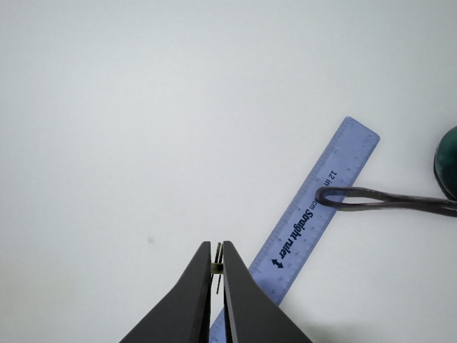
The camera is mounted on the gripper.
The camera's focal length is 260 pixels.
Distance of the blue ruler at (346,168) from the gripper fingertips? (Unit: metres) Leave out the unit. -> 0.13
